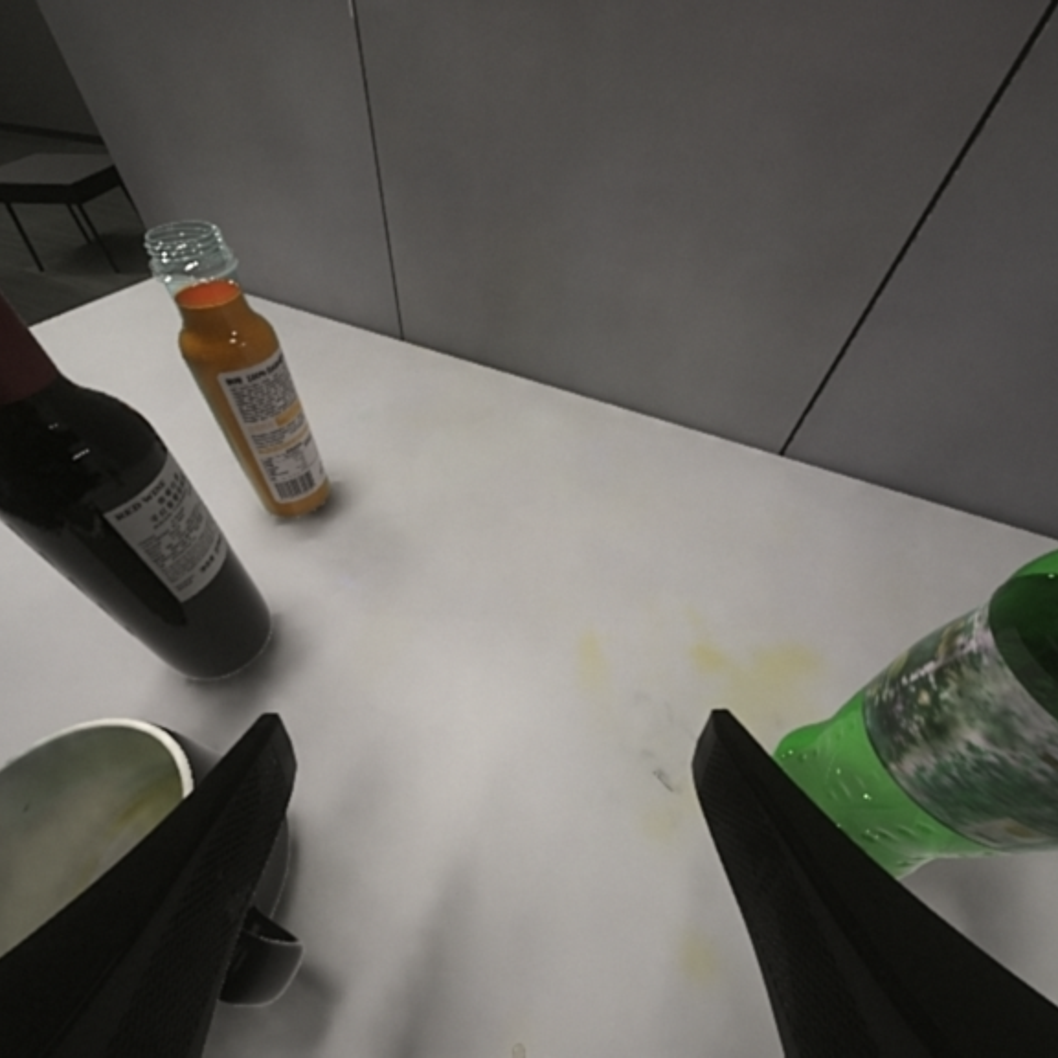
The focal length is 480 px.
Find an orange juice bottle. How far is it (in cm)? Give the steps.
Position in the image: (230, 327)
Opposite edges: (198, 387), (280, 346)
Size in pixels = √((280 - 198)² + (387 - 346)²) = 92 px
Real size ≈ 5.3 cm
Depth = focal length × real size / size in pixels = 480 × 5.3 / 92 = 27.7 cm
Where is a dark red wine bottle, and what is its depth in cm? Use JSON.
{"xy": [180, 572], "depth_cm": 21.8}
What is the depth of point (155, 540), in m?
0.201
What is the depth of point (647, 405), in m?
0.450
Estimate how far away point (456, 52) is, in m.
0.339
